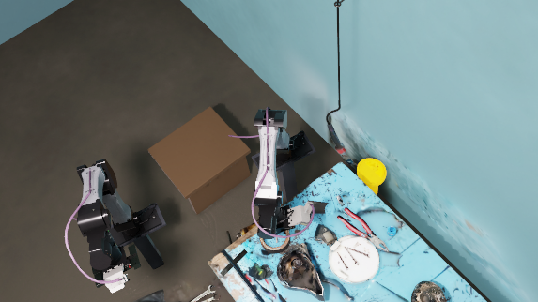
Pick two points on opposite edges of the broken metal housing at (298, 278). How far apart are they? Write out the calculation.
True span ≈ 12.3 cm
Edges: (281, 285), (316, 271)
Span in pixels = √((316 − 281)² + (285 − 271)²) = 38 px
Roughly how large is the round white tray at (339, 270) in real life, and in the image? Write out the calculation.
True span ≈ 16.6 cm
Edges: (328, 259), (379, 259)
Span in pixels = 379 − 328 = 51 px
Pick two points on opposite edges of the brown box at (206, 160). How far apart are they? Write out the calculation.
True span ≈ 35.0 cm
Edges: (181, 126), (229, 191)
Span in pixels = √((229 − 181)² + (191 − 126)²) = 81 px
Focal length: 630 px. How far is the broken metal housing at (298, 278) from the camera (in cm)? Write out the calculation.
Depth = focal length × true span ÷ span in pixels = 630 × 12.3 ÷ 38 = 203.9 cm
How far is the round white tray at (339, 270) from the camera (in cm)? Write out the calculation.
Depth = focal length × true span ÷ span in pixels = 630 × 16.6 ÷ 51 = 205.1 cm
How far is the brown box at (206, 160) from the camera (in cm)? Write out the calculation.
Depth = focal length × true span ÷ span in pixels = 630 × 35.0 ÷ 81 = 272.2 cm
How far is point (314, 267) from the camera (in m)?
2.062
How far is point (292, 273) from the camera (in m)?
2.023
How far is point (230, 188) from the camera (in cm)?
272.7
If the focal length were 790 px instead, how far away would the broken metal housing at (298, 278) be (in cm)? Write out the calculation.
Depth = focal length × true span ÷ span in pixels = 790 × 12.3 ÷ 38 = 255.7 cm
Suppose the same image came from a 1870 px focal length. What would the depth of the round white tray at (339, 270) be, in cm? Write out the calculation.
Depth = focal length × true span ÷ span in pixels = 1870 × 16.6 ÷ 51 = 608.7 cm
